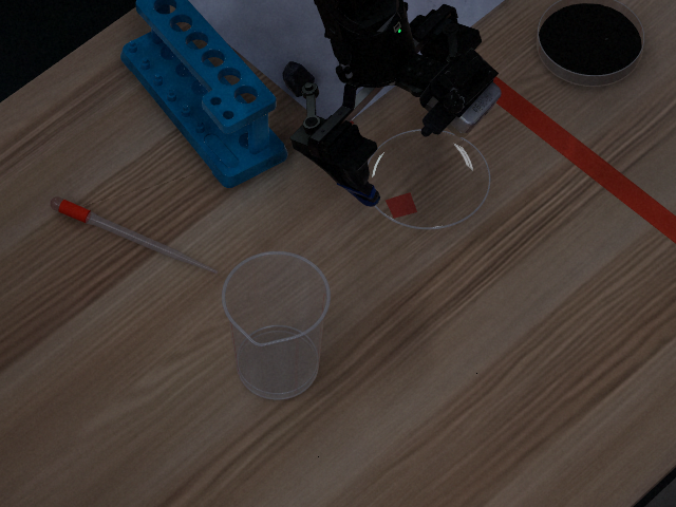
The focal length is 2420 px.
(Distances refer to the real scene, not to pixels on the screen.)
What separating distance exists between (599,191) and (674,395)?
19.2 cm

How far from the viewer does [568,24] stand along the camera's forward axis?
1.984 m

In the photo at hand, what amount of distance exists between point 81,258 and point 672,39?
520 mm

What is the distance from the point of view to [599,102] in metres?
1.942

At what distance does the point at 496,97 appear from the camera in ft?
5.687

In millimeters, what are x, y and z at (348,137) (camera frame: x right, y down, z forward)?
(7, -84, 1755)

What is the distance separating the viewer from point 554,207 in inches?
74.12

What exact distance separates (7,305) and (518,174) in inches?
16.18

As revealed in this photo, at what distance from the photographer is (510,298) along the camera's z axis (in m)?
1.833

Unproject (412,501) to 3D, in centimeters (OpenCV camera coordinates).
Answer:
(5.3, 17.8, 173.3)

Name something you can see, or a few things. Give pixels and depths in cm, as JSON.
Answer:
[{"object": "blue tube rack", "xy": [194, 111], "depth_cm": 191.8}, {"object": "clear dropper", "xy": [72, 209], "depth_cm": 186.6}, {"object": "clear cup", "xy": [283, 339], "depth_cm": 169.8}, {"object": "dark gray mineral", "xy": [293, 74], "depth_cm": 193.1}]

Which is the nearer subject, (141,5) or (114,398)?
(114,398)

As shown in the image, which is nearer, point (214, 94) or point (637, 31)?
point (214, 94)

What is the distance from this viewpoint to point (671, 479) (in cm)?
176.6

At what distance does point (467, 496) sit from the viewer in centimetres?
173.5

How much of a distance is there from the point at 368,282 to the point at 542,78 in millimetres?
246

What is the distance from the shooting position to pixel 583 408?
5.834 feet
